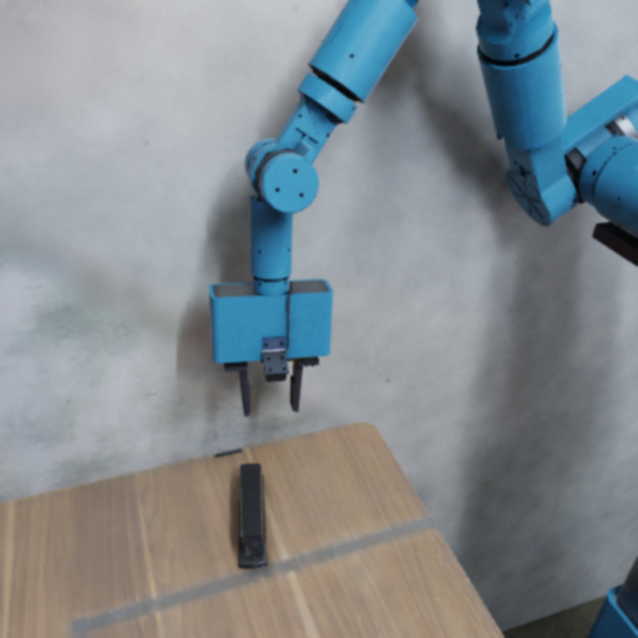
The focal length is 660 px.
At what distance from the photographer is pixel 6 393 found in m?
0.844

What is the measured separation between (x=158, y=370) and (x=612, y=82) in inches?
29.12

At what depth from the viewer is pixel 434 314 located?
1.025 meters

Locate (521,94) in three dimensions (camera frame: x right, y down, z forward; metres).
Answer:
(0.214, -0.238, 0.695)

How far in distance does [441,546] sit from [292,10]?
2.300ft

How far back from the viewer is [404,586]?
33.38 inches

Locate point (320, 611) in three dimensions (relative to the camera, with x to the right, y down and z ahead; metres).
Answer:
(0.002, 0.362, 0.815)

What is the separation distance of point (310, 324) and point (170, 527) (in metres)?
0.369

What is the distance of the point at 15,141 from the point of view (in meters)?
0.687

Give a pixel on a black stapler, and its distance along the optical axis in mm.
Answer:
[252, 533], 836 mm

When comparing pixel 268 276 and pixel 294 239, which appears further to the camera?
pixel 294 239

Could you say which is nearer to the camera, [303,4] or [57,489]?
[303,4]

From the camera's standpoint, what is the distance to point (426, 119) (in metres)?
0.837

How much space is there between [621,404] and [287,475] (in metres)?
0.749

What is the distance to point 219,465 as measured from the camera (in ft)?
3.302

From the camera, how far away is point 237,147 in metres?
0.773

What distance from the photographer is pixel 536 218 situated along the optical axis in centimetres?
90.1

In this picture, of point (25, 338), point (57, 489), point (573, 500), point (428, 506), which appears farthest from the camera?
point (573, 500)
